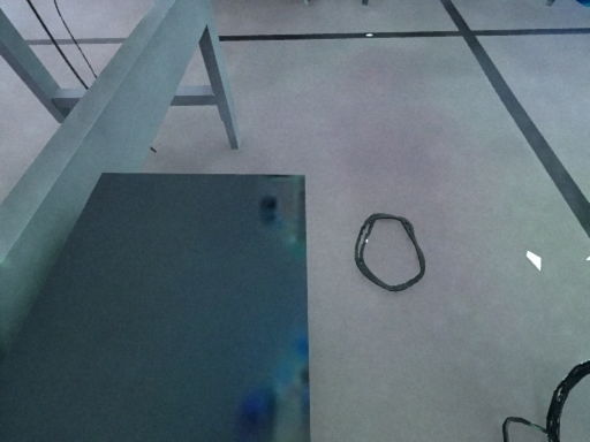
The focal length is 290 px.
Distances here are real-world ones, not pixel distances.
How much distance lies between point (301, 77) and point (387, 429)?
1454mm

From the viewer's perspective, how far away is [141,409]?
0.660 ft

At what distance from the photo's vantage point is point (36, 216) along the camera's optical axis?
295 mm

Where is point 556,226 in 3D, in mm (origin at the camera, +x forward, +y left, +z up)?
(916, -830, -16)

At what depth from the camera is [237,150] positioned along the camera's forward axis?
1171 millimetres

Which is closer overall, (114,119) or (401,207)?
(114,119)

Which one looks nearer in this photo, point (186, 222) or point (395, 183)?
point (186, 222)

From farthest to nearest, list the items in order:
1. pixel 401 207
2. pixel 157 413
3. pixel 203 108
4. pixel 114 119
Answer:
pixel 203 108
pixel 401 207
pixel 114 119
pixel 157 413

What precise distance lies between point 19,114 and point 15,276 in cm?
161.1

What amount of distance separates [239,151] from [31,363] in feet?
3.358

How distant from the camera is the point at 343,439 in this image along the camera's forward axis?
0.633 metres

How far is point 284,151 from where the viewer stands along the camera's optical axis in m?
1.157

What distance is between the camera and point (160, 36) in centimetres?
53.9

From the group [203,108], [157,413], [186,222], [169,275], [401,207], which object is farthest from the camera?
[203,108]

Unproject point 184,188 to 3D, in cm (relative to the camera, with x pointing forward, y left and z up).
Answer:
(31.6, 12.1, 3.6)

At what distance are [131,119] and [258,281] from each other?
36.9 cm

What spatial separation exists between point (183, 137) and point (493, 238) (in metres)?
1.214

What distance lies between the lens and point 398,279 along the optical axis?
836 mm

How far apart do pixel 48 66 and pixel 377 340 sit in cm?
216.7

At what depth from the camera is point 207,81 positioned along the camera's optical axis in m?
1.471

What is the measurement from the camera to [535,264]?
84.4 centimetres

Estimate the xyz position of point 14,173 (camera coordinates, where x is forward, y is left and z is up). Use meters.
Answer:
(1.143, 1.113, 0.190)

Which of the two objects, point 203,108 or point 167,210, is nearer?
point 167,210
